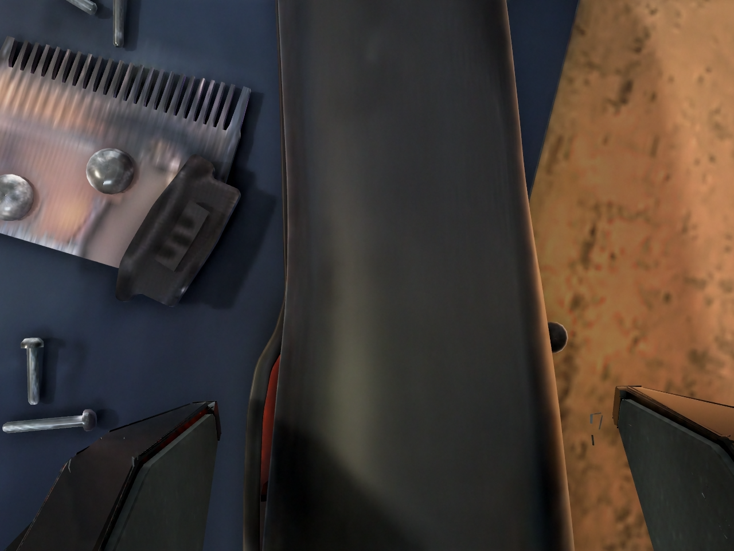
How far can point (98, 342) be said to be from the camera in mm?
141

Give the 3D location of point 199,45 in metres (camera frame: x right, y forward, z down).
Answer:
(-0.032, 0.148, -0.044)

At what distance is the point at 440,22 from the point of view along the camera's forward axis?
0.332 feet

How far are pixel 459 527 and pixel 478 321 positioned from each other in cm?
2.5

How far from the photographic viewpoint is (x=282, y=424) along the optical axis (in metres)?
0.100

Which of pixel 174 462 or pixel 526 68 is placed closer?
pixel 174 462

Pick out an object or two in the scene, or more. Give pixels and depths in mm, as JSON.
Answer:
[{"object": "silver screw", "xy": [86, 422], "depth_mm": 135}, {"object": "black ridged block", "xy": [190, 203], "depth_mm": 134}, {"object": "grey screw", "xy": [116, 38], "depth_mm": 143}, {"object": "blade screw", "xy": [102, 169], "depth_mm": 138}, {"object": "silver toothed blade", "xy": [32, 107], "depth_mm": 141}]

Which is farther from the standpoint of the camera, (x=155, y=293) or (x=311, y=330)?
(x=155, y=293)

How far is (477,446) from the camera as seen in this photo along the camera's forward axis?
9.3 cm

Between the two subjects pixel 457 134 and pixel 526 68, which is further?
pixel 526 68

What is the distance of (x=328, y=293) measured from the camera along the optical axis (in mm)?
98

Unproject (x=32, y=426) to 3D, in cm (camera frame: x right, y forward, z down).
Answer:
(-5.8, 13.5, 2.6)

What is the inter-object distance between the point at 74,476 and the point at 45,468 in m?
0.072

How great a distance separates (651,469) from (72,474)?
0.213 ft

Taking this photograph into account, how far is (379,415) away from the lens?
3.69 inches

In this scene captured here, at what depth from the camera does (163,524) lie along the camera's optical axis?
0.080 meters

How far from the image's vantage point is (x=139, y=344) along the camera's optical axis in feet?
0.464
